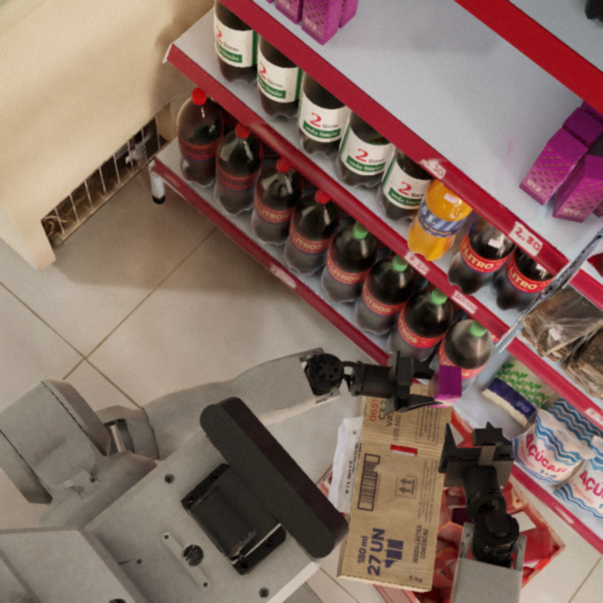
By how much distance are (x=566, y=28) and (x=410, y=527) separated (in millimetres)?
970

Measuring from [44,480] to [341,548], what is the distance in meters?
0.888

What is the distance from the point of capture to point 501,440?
4.665ft

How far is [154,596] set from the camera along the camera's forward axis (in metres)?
0.915

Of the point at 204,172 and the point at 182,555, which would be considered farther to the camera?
the point at 204,172

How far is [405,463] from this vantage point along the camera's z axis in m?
1.757

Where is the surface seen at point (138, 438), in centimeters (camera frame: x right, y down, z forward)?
(-25.6, 21.6, 148.1)

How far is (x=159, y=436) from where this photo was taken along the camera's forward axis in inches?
58.48

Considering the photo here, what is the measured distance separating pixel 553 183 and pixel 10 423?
2.692 feet

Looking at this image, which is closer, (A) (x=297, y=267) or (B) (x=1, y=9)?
(B) (x=1, y=9)

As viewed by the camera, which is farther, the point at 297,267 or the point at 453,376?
the point at 297,267

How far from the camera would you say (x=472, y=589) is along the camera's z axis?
133.9cm

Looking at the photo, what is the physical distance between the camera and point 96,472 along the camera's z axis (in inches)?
39.78

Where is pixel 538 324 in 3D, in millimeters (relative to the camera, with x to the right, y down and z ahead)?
(406, 40, 1611)

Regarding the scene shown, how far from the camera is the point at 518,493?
185.7 centimetres

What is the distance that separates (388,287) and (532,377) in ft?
1.416

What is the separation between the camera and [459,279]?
5.563ft
